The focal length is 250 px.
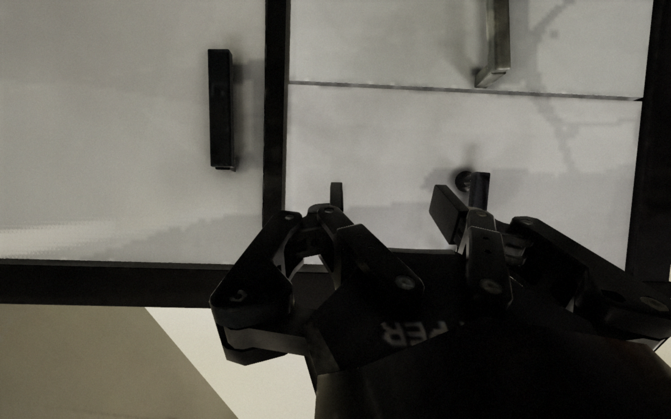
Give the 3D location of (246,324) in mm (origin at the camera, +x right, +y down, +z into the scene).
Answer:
(-26, 34, 73)

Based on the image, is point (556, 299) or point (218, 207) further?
point (218, 207)

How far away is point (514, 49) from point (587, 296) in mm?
242

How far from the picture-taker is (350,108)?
0.227 metres

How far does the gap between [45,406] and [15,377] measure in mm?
92

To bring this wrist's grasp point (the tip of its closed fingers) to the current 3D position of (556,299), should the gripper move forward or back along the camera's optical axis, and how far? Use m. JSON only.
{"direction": "back", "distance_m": 0.070}

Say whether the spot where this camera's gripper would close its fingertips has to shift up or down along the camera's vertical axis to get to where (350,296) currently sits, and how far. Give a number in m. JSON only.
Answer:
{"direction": "down", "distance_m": 0.038}

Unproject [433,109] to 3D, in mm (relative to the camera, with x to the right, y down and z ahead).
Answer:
(89, -91, 229)

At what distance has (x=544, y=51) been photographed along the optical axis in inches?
9.00

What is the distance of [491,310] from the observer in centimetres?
7.1

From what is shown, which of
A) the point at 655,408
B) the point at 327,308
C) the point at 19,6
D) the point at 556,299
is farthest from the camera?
the point at 19,6

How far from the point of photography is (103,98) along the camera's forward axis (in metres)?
0.220

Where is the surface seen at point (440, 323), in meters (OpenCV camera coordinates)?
(0.029, 0.031, 0.069)

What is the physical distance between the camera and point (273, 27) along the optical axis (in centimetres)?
21.8

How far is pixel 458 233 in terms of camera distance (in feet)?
0.436

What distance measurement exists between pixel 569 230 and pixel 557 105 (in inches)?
4.63

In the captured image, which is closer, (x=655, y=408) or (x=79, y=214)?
(x=655, y=408)

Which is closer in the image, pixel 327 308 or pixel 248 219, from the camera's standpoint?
pixel 327 308

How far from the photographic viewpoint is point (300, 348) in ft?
0.245

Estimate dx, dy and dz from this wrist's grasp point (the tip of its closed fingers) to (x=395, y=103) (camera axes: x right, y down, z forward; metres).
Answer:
(0.021, -0.085, 0.056)

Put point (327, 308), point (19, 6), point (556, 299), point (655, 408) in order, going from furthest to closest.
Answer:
point (19, 6) → point (556, 299) → point (327, 308) → point (655, 408)

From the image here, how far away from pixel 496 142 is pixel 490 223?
0.519ft

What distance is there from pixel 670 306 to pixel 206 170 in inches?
10.64

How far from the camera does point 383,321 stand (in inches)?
2.73

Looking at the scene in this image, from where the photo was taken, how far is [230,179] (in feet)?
0.743

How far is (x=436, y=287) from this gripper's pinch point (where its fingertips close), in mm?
96

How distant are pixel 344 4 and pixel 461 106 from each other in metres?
0.138
